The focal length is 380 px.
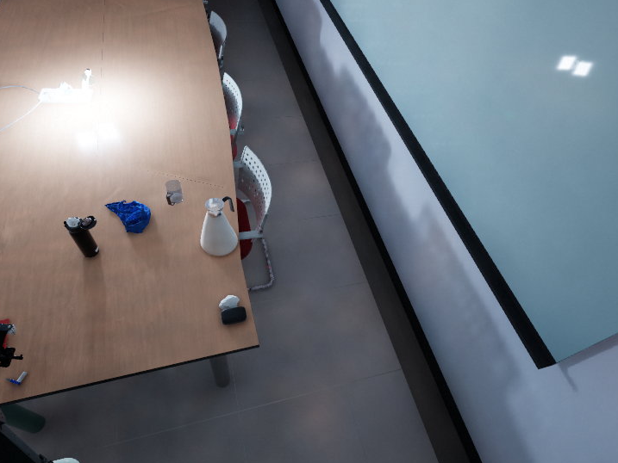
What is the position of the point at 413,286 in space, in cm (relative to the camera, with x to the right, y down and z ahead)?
(65.3, 34.2, 238.9)

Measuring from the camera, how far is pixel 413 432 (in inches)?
82.92

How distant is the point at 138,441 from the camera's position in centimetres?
193.3

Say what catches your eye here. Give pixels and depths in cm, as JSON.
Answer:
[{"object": "clear glass cup", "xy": [177, 198], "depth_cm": 185.5}, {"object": "chair", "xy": [244, 229], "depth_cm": 217.9}, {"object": "black insulated bottle", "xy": [84, 245], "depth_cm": 158.9}, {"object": "white jug", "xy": [214, 239], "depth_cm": 166.6}, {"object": "blue crumpled cloth", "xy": [139, 216], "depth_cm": 177.2}, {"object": "white power strip", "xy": [80, 95], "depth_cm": 221.6}]

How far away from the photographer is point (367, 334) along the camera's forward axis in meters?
2.406

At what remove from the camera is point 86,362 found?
1414 millimetres

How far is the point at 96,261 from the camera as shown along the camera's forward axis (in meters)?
1.655

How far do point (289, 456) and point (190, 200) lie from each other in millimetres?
1397

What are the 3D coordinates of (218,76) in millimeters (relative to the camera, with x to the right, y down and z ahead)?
(-604, -1040, 2546)

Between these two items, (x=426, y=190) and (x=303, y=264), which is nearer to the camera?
(x=426, y=190)

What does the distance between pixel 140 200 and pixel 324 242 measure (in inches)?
52.13

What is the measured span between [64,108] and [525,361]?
105.03 inches

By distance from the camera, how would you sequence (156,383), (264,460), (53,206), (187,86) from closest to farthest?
(53,206)
(264,460)
(156,383)
(187,86)

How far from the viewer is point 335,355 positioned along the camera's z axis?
2302mm

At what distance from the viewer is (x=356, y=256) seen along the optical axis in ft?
8.993

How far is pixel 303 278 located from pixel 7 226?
1.604 meters

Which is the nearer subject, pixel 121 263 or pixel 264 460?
pixel 121 263

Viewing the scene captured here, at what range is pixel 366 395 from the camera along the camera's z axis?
2.190 metres
